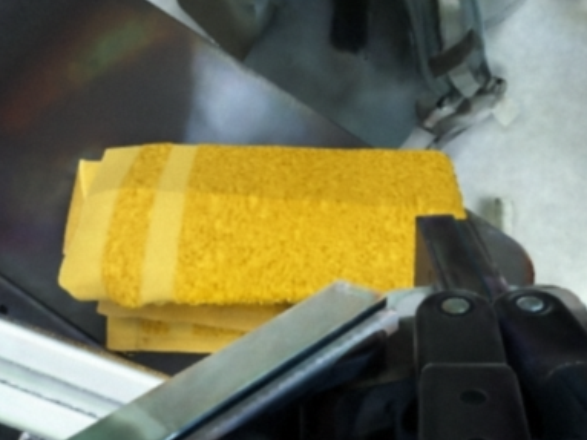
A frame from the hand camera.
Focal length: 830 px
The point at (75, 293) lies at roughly 34.8 cm from the camera.
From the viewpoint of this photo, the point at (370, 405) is 11.9 cm away.
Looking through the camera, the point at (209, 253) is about 34.8 cm away.
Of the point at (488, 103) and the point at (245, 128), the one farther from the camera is the point at (488, 103).
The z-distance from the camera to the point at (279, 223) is 35.6 cm.
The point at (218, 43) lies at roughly 116.1 cm from the camera.
